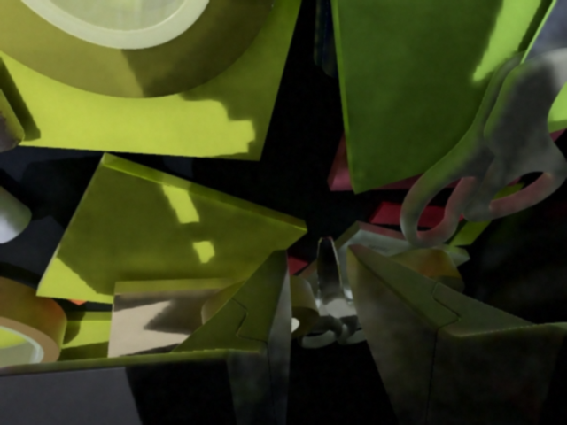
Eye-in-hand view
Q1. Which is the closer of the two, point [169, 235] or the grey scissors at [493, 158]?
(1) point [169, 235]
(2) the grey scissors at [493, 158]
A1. (2) the grey scissors at [493, 158]

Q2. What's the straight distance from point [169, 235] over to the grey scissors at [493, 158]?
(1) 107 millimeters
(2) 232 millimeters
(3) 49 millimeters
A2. (1) 107 millimeters

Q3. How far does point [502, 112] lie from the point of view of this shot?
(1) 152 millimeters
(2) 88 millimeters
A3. (2) 88 millimeters

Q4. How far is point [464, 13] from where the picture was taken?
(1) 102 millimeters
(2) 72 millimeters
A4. (2) 72 millimeters

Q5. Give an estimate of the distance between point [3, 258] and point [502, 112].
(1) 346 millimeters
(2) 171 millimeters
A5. (2) 171 millimeters

